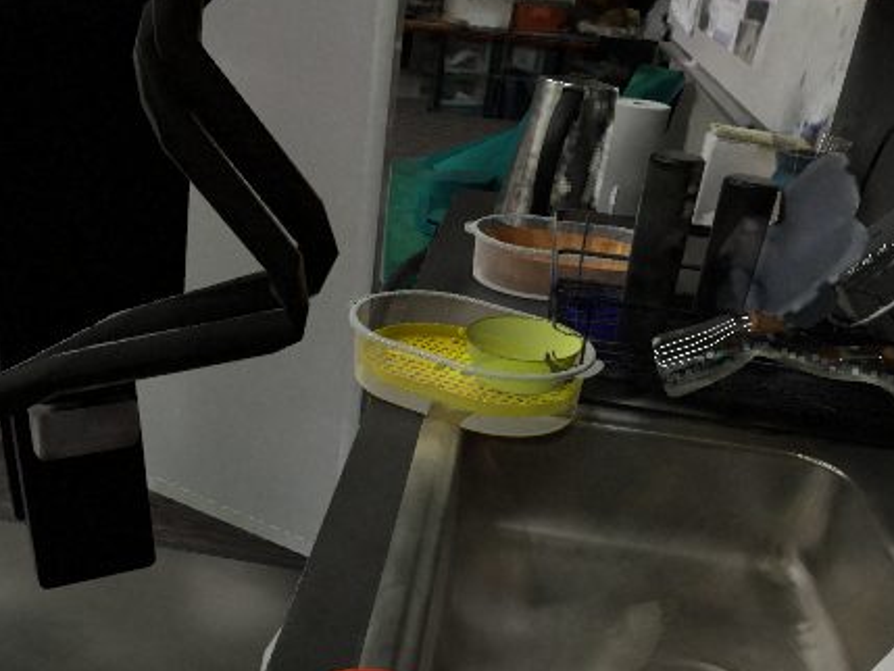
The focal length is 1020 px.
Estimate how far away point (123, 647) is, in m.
1.970
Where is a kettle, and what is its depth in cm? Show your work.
Position in the image: (574, 146)
Endpoints: (519, 140), (606, 158)
Size in pixels = sqrt((606 - 519)^2 + (158 - 140)^2) = 89 px
Physical size: about 13.2 cm
Depth = focal length * physical size / size in pixels = 1020 * 13.2 / 89 = 151.3 cm
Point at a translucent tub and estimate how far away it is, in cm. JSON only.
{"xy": [465, 399], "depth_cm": 96.2}
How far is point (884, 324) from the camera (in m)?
1.347
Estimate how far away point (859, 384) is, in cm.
112.2
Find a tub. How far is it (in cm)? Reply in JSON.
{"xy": [513, 269], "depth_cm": 132.0}
